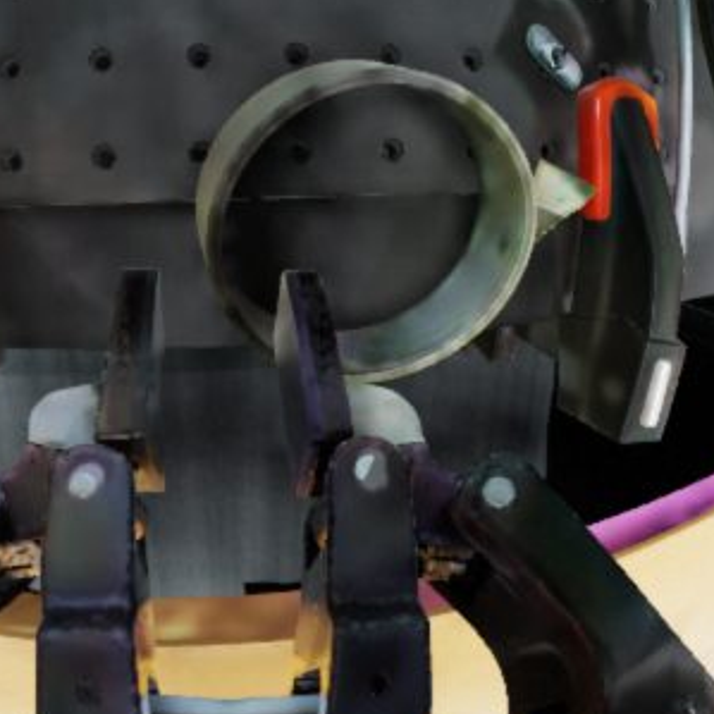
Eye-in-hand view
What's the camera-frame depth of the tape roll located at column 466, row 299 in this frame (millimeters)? 158 mm, roughly.
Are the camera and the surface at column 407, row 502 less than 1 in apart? No
